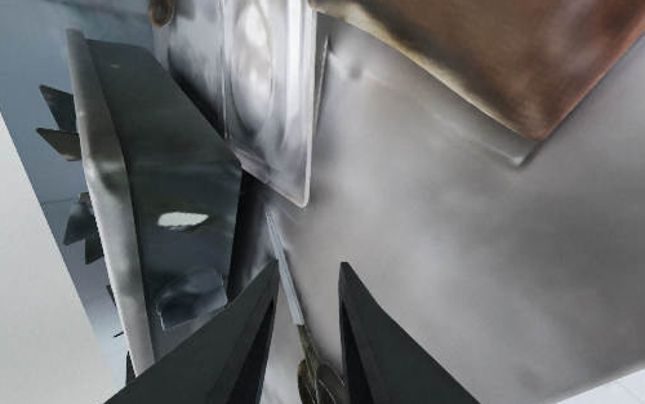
**What's the z-distance of the long handled spoon at (156, 10) from the camera? No need to be exact.**
Approximately 0.33 m.

**Depth to point (208, 102), please. No need to be exact.**
Looks like 0.30 m.

**What's the distance from my viewpoint to point (477, 322)? No need to be exact.**
0.12 m from the camera.

**what depth is point (605, 345) at
No need to be exact.**
0.09 m, roughly.

**Please report how much more distance separates the camera from point (160, 80) than from point (511, 133). No need to be exact.**
It's 0.18 m deeper.

**I need to know if point (345, 172) is closer than 0.3 m to the camera. Return a boolean.**
True

**How far into the scene is point (158, 75), counting from the camera? No need to be exact.**
Looks like 0.28 m.

**Distance of the long handled spoon at (156, 10) relative to point (208, 102)? No need to be exact.**
Around 0.19 m.

